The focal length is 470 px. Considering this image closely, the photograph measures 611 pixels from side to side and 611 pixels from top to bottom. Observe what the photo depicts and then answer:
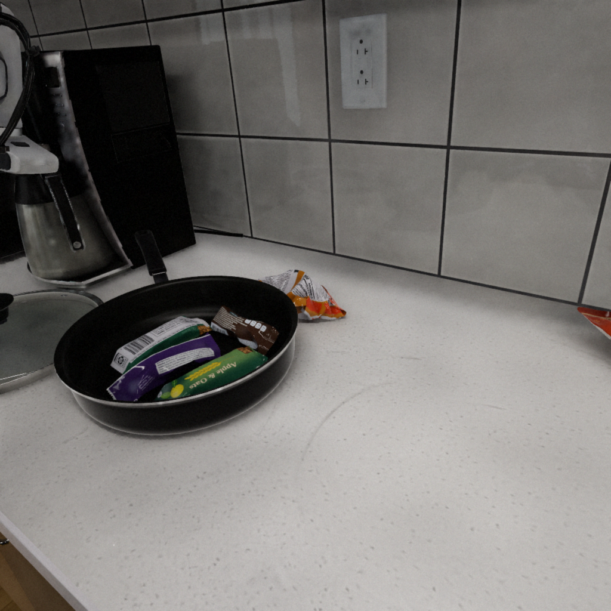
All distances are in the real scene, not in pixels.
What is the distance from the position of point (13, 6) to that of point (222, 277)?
0.987 metres

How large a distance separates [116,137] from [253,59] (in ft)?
0.869

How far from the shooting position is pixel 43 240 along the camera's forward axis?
79.7 centimetres

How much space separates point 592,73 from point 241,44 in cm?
53.5

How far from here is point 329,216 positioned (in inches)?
33.29

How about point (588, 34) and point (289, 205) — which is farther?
point (289, 205)

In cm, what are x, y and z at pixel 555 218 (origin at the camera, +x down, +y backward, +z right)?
(-11.6, -62.9, 33.1)

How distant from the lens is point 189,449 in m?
0.468

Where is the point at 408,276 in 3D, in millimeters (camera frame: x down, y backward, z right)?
(-48, -779, 169)

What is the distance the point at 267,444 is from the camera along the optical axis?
0.467 metres

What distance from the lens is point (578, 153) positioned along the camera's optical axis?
58.3 cm

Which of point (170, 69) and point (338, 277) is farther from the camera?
point (170, 69)

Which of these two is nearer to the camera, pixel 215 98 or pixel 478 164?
pixel 478 164

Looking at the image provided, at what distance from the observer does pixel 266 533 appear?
0.381 metres

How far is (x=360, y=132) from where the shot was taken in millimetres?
740

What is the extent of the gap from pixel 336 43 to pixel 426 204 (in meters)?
0.273

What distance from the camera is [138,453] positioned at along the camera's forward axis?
0.468 meters

